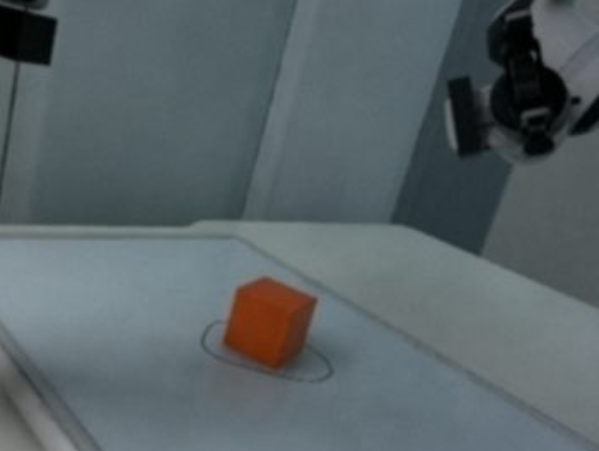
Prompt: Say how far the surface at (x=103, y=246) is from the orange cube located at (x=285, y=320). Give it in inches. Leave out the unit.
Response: 10.2

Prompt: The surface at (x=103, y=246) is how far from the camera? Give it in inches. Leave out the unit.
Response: 25.5

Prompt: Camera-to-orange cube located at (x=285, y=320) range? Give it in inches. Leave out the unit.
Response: 19.0

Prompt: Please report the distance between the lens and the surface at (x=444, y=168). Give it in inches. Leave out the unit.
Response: 54.1

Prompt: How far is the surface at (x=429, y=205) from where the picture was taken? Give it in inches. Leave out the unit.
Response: 54.6

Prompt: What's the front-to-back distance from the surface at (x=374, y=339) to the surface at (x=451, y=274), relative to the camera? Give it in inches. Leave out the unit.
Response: 14.8

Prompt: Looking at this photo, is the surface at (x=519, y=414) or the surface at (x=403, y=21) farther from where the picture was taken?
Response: surface at (x=403, y=21)

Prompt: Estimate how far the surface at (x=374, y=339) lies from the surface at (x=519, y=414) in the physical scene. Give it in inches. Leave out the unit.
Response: 5.3

